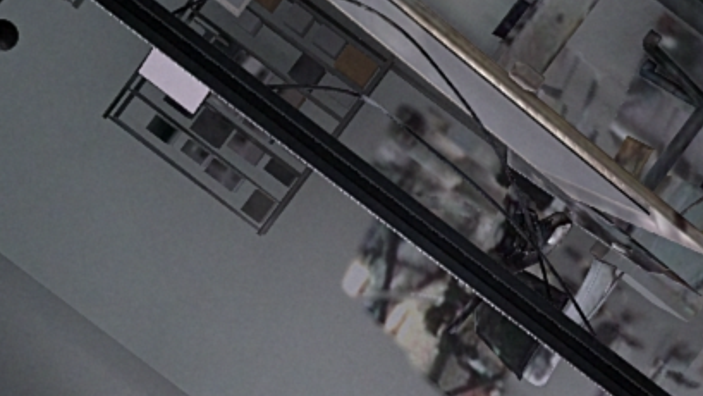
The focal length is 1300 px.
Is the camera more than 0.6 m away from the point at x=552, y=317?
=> Yep.
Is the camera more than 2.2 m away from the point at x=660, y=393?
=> Nope.
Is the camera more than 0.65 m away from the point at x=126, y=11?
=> Yep.
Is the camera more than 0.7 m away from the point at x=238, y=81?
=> Yep.
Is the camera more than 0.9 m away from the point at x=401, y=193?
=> Yep.
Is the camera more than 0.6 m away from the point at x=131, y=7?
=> Yep.
